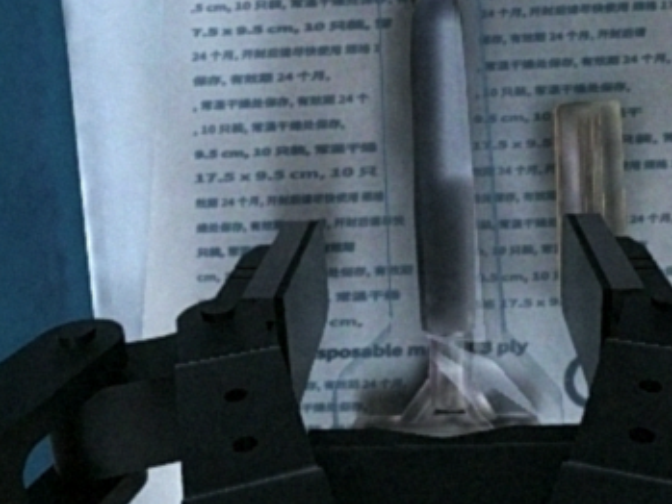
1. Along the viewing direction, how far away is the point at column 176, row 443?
5 inches.
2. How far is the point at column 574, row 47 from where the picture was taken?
6 inches.
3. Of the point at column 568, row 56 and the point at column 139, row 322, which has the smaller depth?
The point at column 568, row 56.
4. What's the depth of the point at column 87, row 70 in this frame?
7 inches.
